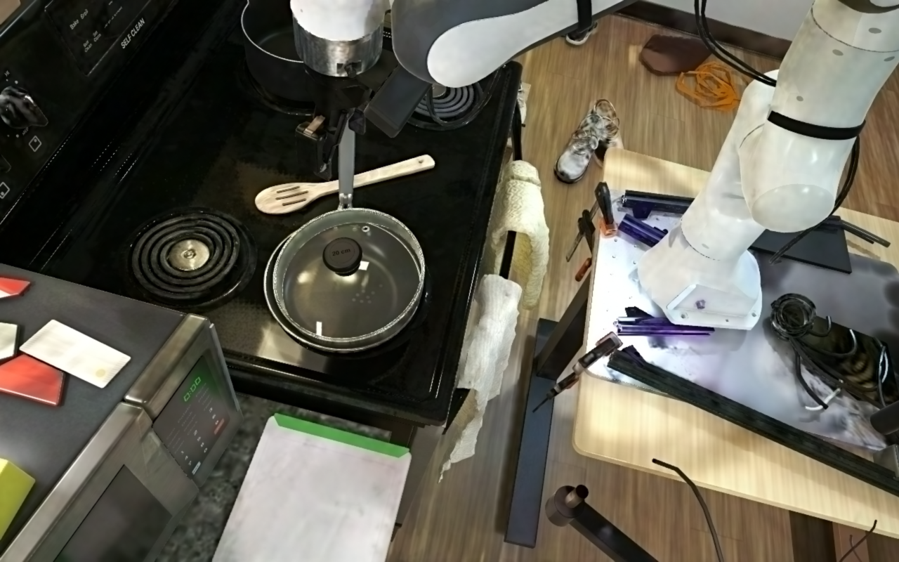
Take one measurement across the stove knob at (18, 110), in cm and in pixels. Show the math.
Real span ≈ 4.0 cm
Endpoints: (3, 120), (35, 101)
Span in the image = √((35 - 3)² + (120 - 101)²) = 37 px
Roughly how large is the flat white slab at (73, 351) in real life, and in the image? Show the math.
Real span ≈ 8.7 cm
Endpoints: (35, 334), (118, 372)
Span in the image = √((118 - 35)² + (372 - 334)²) = 91 px
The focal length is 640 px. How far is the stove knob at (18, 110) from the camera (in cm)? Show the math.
Distance from the camera = focal length × real span / span in the image = 640 × 4.0 / 37 = 69.2 cm
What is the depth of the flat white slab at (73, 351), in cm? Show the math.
Distance from the camera = focal length × real span / span in the image = 640 × 8.7 / 91 = 61.2 cm
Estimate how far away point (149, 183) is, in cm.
97.1
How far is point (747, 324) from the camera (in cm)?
110.1
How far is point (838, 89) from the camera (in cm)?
71.4
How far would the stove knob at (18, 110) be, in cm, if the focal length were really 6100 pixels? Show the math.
Distance from the camera = focal length × real span / span in the image = 6100 × 4.0 / 37 = 659.5 cm
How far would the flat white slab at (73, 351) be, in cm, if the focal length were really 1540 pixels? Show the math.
Distance from the camera = focal length × real span / span in the image = 1540 × 8.7 / 91 = 147.2 cm
